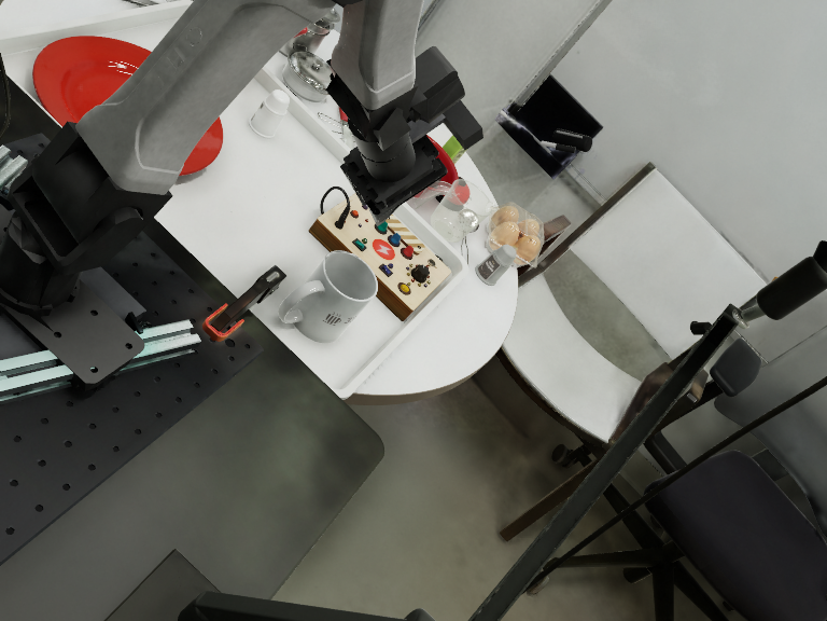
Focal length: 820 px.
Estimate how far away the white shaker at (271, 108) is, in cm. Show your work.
Physical size ≈ 7.7 cm
Edges: (258, 134), (281, 90)
Apparent size = √((281 − 258)² + (134 − 90)²) = 50 px
Depth = focal length × physical size ÷ apparent size = 820 × 7.7 ÷ 50 = 126.3 cm
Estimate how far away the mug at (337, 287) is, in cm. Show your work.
Physical size ≈ 12.5 cm
Edges: (299, 332), (362, 260)
Apparent size = √((362 − 299)² + (332 − 260)²) = 96 px
Depth = focal length × physical size ÷ apparent size = 820 × 12.5 ÷ 96 = 106.8 cm
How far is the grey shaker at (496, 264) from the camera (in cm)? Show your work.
Physical size ≈ 7.7 cm
Edges: (480, 280), (513, 248)
Apparent size = √((513 − 480)² + (280 − 248)²) = 46 px
Depth = focal length × physical size ÷ apparent size = 820 × 7.7 ÷ 46 = 137.3 cm
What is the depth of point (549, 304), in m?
2.21
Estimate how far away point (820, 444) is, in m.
2.02
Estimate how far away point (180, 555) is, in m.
0.63
